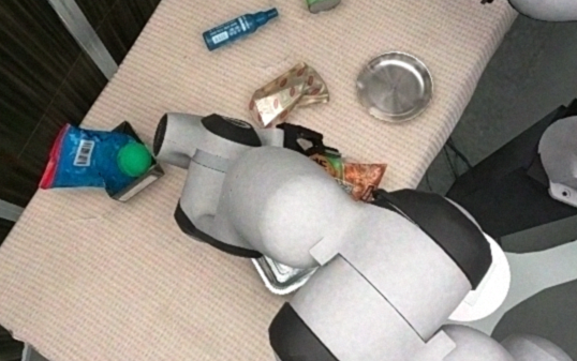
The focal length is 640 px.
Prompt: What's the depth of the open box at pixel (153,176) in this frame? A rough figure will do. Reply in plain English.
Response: In this image, the depth of the open box at pixel (153,176) is roughly 1.2 m.

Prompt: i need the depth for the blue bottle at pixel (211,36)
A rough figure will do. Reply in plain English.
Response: In camera coordinates, the blue bottle at pixel (211,36) has a depth of 1.2 m.

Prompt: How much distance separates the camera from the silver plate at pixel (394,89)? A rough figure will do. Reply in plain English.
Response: As far as I can tell, the silver plate at pixel (394,89) is 1.2 m from the camera.

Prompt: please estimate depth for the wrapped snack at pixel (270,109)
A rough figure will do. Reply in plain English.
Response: As far as I can tell, the wrapped snack at pixel (270,109) is 1.2 m from the camera.

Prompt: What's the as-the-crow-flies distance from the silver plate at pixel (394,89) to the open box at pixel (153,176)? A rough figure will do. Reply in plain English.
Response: The open box at pixel (153,176) lies at a distance from the silver plate at pixel (394,89) of about 0.5 m.

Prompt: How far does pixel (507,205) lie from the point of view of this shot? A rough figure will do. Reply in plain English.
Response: From the lens, pixel (507,205) is about 1.5 m away.

